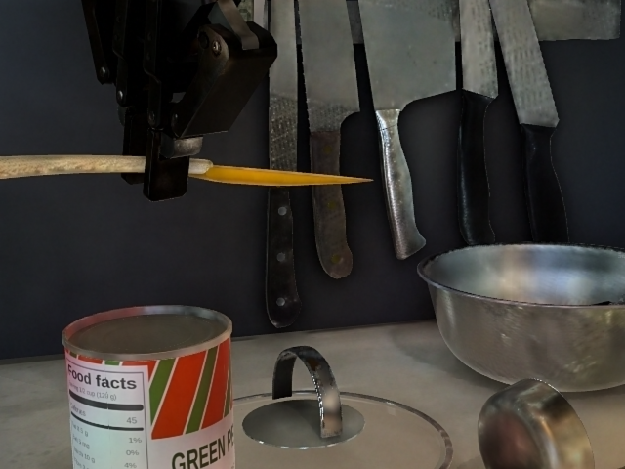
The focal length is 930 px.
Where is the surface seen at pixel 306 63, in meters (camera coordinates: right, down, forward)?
(-0.005, -0.134, 0.726)

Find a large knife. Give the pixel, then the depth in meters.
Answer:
[332, 87], 0.736 meters

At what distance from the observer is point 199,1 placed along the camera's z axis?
387 millimetres

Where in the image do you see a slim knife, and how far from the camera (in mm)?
(538, 102), 788 mm

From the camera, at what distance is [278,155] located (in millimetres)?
734

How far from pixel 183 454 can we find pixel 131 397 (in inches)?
1.36

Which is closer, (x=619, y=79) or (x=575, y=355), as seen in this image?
(x=575, y=355)

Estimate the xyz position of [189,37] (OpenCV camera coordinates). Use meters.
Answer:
(-0.054, -0.086, 0.406)

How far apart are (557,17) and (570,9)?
1.4 cm

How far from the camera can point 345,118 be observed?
2.502 ft

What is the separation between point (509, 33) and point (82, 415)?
1.699 feet

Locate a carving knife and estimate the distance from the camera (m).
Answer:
[478,234], 0.789 m

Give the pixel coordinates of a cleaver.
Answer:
(415, 50)

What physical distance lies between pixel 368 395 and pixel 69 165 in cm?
28.0

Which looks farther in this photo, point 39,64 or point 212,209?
point 212,209

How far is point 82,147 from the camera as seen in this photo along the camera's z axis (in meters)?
0.713

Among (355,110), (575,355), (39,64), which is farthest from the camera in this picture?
(355,110)

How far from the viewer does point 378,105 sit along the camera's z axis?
748 millimetres

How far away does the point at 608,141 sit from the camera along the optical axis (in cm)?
83.0

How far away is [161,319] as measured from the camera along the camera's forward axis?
1.451 feet

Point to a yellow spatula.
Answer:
[11,167]

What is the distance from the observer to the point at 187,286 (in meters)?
0.754
